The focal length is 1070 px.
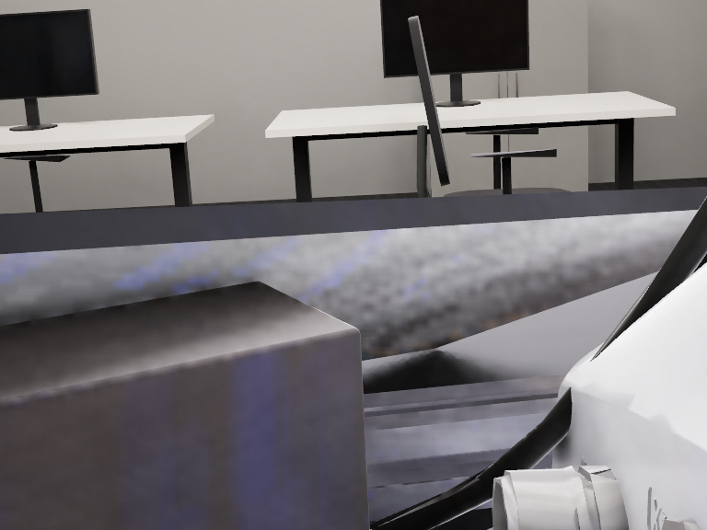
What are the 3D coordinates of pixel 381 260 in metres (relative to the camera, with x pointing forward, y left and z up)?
(0.232, -0.006, 0.001)

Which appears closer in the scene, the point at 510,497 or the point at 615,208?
the point at 510,497

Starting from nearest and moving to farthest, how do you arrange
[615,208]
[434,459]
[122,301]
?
1. [122,301]
2. [615,208]
3. [434,459]

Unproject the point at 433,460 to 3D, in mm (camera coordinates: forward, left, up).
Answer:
(275, -20, -50)

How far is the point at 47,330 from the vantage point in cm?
19.0

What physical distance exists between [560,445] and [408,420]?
0.171ft

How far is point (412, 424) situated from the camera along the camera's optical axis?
26.4 centimetres

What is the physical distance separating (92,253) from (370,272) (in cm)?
9.1

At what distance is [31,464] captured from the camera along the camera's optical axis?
159 millimetres

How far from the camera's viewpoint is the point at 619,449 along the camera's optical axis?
17.3 centimetres

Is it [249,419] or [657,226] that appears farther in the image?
[657,226]

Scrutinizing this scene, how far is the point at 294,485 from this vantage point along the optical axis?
182 mm

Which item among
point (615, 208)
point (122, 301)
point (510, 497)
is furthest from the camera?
point (615, 208)

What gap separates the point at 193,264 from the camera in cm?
18.9

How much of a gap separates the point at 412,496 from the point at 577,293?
155 mm

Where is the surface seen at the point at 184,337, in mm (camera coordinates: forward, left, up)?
(182, 29, -12)

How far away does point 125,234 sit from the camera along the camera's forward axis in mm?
165

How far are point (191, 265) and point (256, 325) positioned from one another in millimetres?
16

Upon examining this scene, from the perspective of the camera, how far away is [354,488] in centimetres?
18.8

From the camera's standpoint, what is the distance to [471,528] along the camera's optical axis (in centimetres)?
31.7

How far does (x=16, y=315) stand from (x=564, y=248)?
5.75 inches

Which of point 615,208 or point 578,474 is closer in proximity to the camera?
point 578,474

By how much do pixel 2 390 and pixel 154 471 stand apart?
0.03 metres
